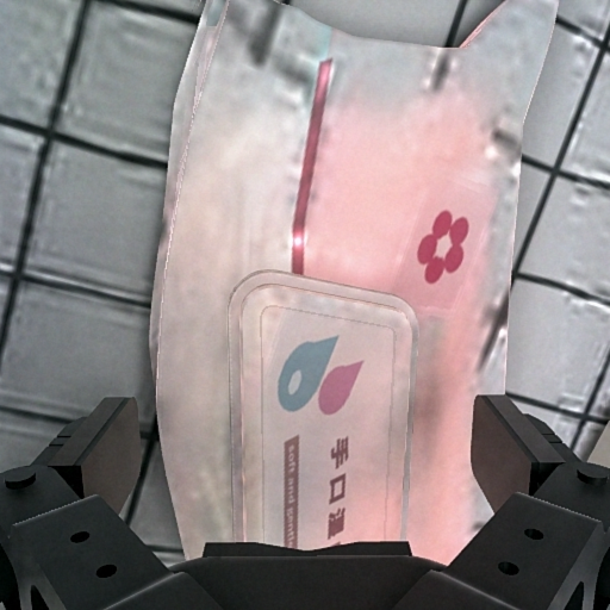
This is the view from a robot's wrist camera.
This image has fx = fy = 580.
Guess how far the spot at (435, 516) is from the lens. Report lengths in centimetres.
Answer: The spot at (435, 516) sits about 17.9 centimetres away.
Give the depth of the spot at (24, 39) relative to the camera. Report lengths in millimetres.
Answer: Estimated at 147 millimetres.
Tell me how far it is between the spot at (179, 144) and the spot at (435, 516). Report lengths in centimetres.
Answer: Estimated: 13.3 centimetres.
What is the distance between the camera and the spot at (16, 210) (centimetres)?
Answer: About 15.6 centimetres from the camera.
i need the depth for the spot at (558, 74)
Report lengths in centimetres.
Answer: Depth: 17.7 centimetres.
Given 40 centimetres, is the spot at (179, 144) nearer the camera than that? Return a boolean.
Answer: True
